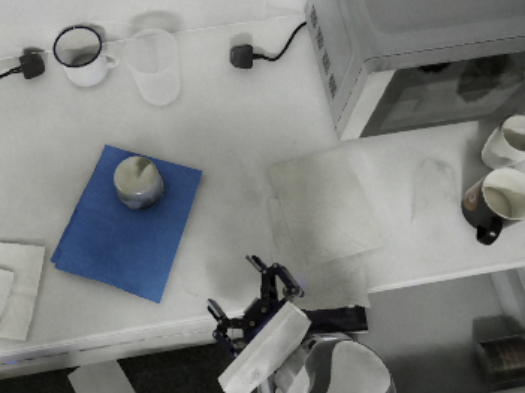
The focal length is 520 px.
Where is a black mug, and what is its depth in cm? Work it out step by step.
Position in the image: (486, 209)
Endpoints: (481, 178), (514, 223)
Apparent size = √((514 − 481)² + (223 − 178)²) = 56 px
True size ≈ 8.6 cm
Depth = focal length × true size / apparent size = 520 × 8.6 / 56 = 79.9 cm
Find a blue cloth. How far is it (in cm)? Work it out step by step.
Position in the image: (142, 239)
Endpoints: (78, 203), (180, 237)
Apparent size = √((180 − 78)² + (237 − 203)²) = 108 px
True size ≈ 19.9 cm
Depth = focal length × true size / apparent size = 520 × 19.9 / 108 = 95.8 cm
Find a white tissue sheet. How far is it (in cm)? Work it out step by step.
Position in the image: (322, 223)
Endpoints: (308, 155), (343, 256)
Apparent size = √((343 − 308)² + (256 − 155)²) = 107 px
True size ≈ 19.5 cm
Depth = focal length × true size / apparent size = 520 × 19.5 / 107 = 94.8 cm
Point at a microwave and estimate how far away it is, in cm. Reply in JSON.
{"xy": [422, 11], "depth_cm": 77.9}
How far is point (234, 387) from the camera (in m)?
0.64
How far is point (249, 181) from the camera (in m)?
0.96
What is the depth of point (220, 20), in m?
1.07
